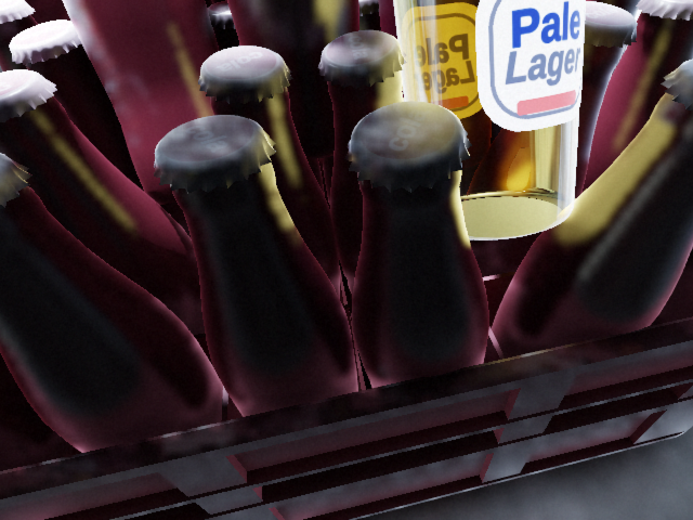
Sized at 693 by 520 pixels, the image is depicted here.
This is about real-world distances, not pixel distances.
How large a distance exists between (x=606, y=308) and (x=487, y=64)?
93mm

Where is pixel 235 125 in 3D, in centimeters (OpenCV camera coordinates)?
(-2.8, -3.5, 10.9)

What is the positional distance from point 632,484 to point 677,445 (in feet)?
0.139

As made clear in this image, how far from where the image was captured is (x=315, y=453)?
0.164 m

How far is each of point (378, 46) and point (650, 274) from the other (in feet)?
0.384

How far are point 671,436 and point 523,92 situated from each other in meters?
0.230

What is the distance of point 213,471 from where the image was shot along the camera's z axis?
0.489 feet

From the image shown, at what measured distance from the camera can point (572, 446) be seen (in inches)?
8.73

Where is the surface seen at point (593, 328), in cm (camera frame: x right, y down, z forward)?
(9.2, 2.5, 14.8)

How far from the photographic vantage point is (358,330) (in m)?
0.150

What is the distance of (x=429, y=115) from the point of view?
9.9 centimetres

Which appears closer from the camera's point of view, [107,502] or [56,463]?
[56,463]

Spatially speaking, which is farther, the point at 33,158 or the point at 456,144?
the point at 33,158

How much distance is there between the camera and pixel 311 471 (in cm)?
16.3

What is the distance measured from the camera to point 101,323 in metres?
0.129

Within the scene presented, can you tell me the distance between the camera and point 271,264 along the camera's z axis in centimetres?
12.0

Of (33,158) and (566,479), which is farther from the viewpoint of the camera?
(566,479)
